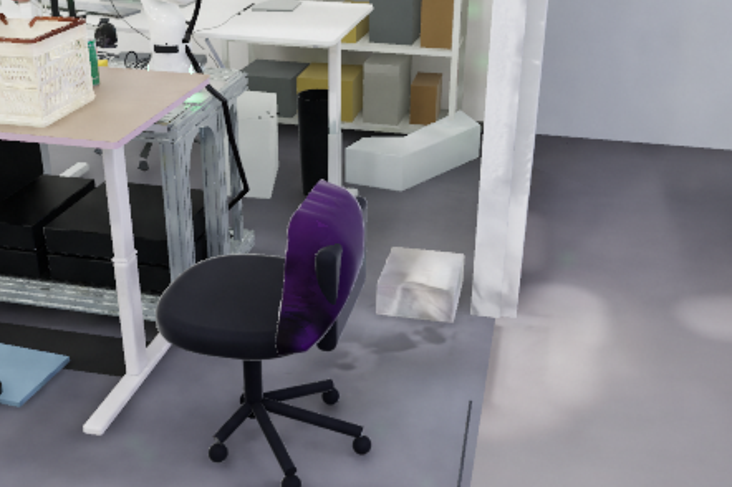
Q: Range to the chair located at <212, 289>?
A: Its depth is about 7.2 feet.
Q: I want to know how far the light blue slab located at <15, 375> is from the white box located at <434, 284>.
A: Around 4.4 feet.
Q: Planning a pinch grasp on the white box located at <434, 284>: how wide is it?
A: I'd put it at 0.9 feet.
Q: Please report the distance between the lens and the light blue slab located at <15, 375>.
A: Approximately 8.5 feet.
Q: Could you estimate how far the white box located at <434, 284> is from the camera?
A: About 9.7 feet.
